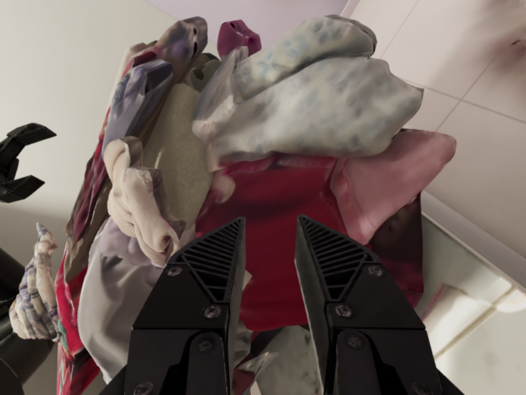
claw tip to the pale floral cloth at <356, 108> distance:
0.16 m
gripper-frame up/down to the printed cloth at <31, 319>:
0.18 m down
gripper lateral delta to the printed cloth at <31, 319>:
0.27 m to the left
jaw tips to the cream garment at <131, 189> forward along the approach axis:
0.08 m
